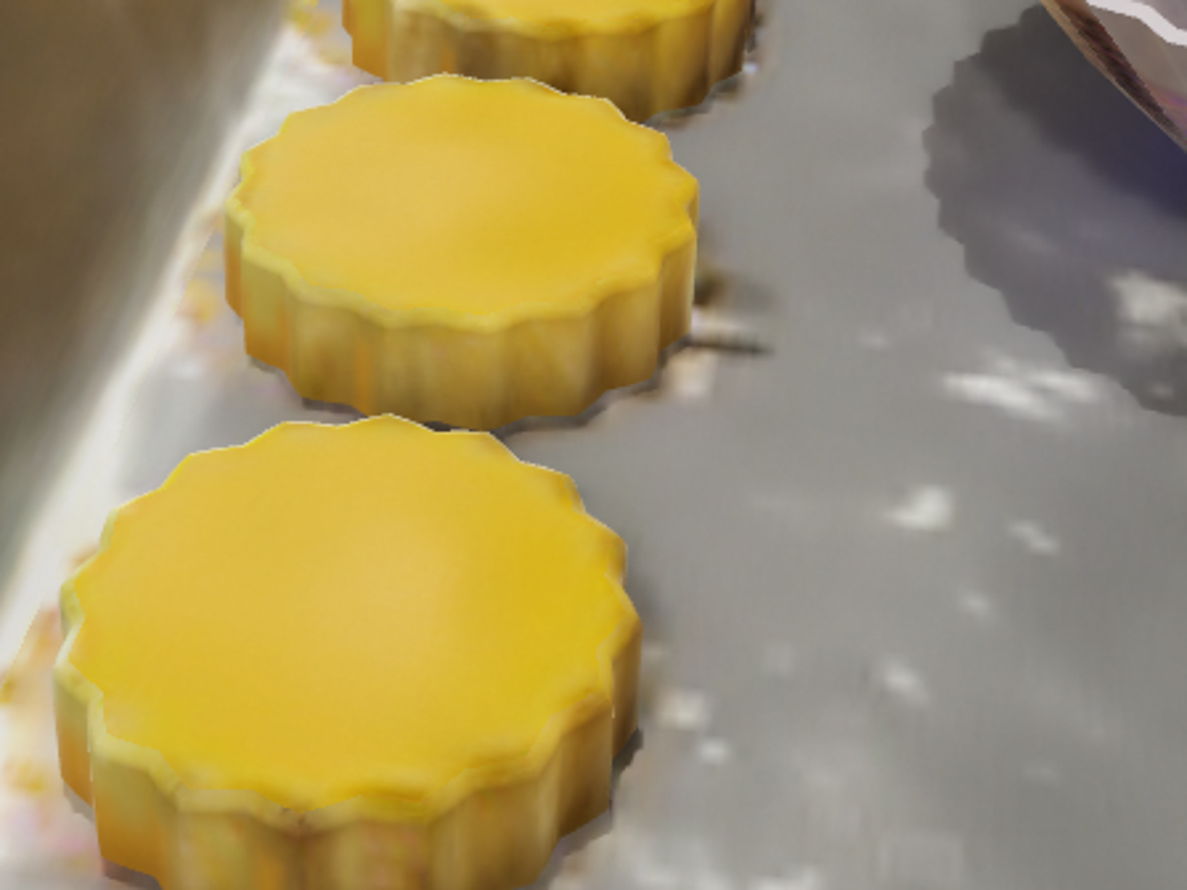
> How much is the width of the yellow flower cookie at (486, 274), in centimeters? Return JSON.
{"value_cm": 3.5}
